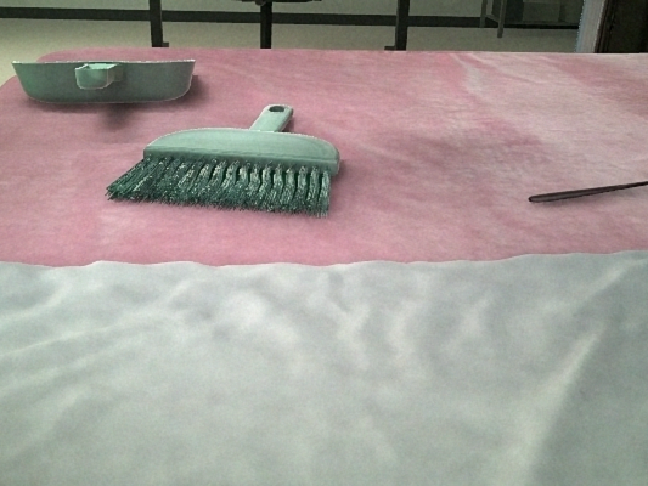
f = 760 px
Is it the case that the green brush at column 274, row 173 is closer to the camera than the spot at pixel column 564, row 371? Answer: No
Estimate the camera's range to the dustpan at column 80, row 77. I need it in metres. Roughly is fine. Answer: 0.50
distance from camera to the spot at pixel column 365, row 282 in metres? Roughly is fine. Answer: 0.32
